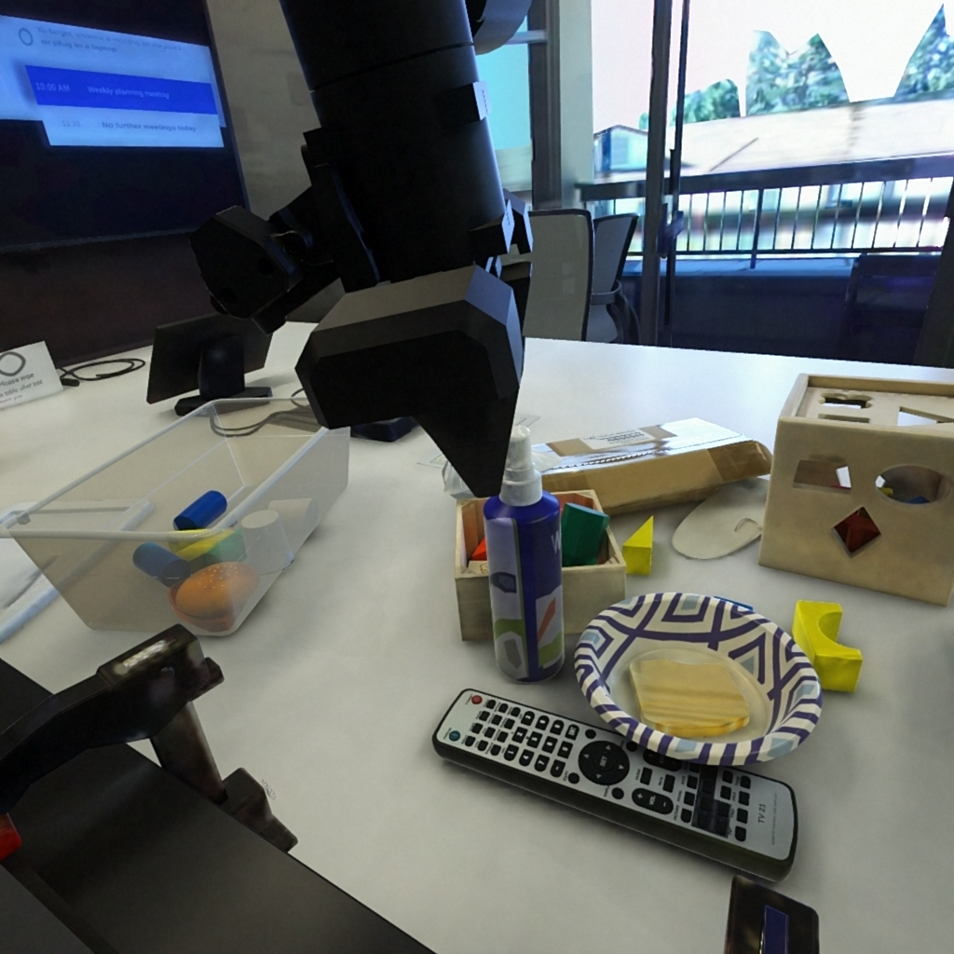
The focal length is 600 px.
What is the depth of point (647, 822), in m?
0.317
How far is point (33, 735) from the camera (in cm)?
18.2
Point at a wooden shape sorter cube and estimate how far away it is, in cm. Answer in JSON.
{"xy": [796, 495], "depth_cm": 49.8}
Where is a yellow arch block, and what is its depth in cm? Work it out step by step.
Pixel: (835, 671)
Endpoints: (808, 601), (846, 691)
Apparent size = sqrt((846 - 808)^2 + (691 - 601)^2) = 98 px
Physical size ≈ 6.6 cm
Depth = focal length * physical size / apparent size = 600 * 6.6 / 98 = 40.4 cm
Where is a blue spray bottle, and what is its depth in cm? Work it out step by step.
Pixel: (515, 565)
Endpoints: (490, 590), (561, 584)
Apparent size = sqrt((561 - 490)^2 + (590 - 584)^2) = 71 px
Physical size ≈ 5.0 cm
Depth = focal length * physical size / apparent size = 600 * 5.0 / 71 = 42.3 cm
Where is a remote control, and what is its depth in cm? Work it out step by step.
Pixel: (535, 759)
Endpoints: (447, 710), (797, 838)
Apparent size = sqrt((797 - 447)^2 + (838 - 710)^2) = 373 px
Physical size ≈ 20.4 cm
Depth = focal length * physical size / apparent size = 600 * 20.4 / 373 = 32.8 cm
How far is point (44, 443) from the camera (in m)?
1.021
